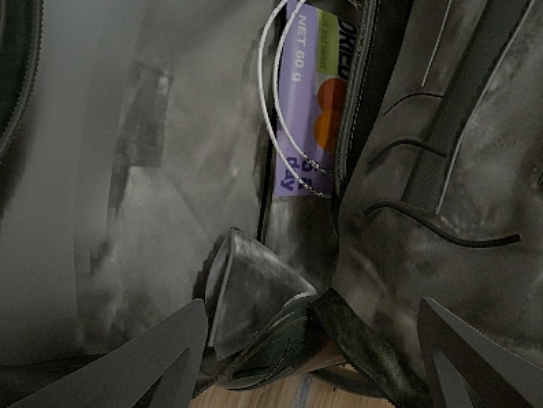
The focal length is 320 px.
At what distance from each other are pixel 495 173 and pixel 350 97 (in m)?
0.097

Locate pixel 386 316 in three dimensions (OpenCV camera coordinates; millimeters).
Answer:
(68, 65, 178)

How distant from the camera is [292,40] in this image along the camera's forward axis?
0.749 ft

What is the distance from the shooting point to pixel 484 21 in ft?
0.460

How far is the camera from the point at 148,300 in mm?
220

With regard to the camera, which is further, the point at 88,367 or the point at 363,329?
the point at 363,329

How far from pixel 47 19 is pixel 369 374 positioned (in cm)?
24.4

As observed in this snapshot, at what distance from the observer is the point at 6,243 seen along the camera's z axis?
0.182 meters

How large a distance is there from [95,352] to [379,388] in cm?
15.9

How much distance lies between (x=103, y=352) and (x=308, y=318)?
12.0 cm

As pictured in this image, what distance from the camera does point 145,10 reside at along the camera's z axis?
0.202 m

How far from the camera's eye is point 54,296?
0.193m

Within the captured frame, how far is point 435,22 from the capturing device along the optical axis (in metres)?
0.167

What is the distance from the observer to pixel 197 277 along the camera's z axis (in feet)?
0.763

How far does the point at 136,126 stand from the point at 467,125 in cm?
18.4

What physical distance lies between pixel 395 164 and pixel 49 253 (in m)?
0.188

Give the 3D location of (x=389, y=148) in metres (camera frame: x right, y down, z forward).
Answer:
(0.068, -0.031, 0.173)

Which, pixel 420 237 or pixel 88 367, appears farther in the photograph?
pixel 420 237

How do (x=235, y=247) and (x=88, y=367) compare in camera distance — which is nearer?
(x=88, y=367)

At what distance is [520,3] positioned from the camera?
130mm

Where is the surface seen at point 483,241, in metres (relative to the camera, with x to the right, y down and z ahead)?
(0.097, 0.017, 0.132)

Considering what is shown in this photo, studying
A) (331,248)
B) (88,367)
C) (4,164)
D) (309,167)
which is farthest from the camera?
(331,248)

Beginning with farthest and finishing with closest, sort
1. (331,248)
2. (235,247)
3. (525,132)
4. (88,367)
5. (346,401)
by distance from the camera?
(346,401)
(331,248)
(235,247)
(525,132)
(88,367)
